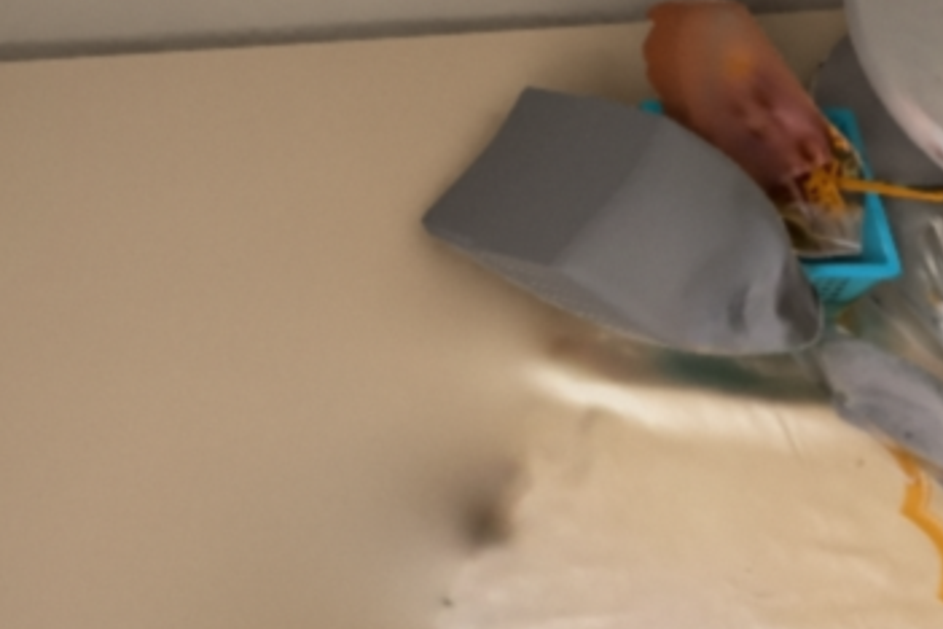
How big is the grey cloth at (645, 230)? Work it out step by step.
Actual size: about 25.9 cm
Edges: (489, 145), (824, 328)
Size in the image = sqrt((824 - 489)^2 + (328 - 145)^2) = 382 px
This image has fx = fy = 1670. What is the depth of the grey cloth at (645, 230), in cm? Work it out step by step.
Distance from the camera = focal length * actual size / size in the image = 1670 * 25.9 / 382 = 113.2 cm
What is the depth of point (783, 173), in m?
1.139
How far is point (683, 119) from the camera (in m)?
1.148
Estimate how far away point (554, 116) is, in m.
1.165
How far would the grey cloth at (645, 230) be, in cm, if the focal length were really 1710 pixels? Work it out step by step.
Distance from the camera = focal length * actual size / size in the image = 1710 * 25.9 / 382 = 115.9 cm
